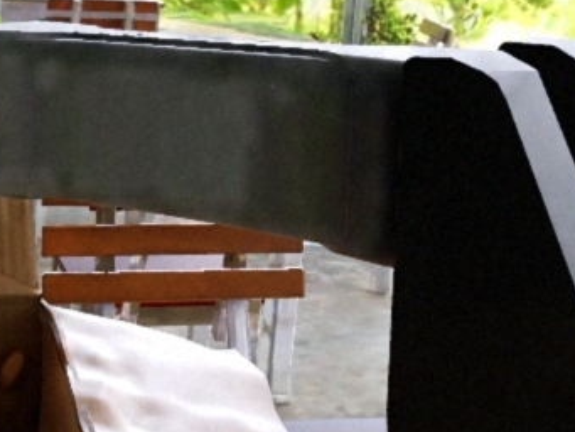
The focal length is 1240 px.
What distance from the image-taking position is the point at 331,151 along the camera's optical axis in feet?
1.10

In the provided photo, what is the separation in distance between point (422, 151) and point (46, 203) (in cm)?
143.9

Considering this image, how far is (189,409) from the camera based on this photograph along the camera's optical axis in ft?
2.55

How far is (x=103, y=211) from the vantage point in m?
1.77

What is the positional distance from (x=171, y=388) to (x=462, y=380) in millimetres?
509

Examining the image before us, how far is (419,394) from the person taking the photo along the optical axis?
317 millimetres

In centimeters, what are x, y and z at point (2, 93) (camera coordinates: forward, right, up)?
(39.4, -9.2, 4.0)

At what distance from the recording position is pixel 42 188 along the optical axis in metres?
0.40

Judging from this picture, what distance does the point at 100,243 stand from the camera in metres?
1.75

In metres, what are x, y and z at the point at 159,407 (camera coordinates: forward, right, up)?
(0.762, -0.079, -0.118)

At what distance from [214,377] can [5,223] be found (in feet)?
0.66

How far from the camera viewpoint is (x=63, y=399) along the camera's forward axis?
0.81 meters

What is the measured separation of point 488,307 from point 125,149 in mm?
130

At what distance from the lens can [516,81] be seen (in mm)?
303

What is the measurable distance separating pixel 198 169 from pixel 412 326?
0.09 m

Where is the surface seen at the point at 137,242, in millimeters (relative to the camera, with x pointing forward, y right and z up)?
(1764, -215, -38)

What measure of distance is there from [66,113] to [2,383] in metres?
0.54

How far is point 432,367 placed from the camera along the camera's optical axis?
1.028 ft
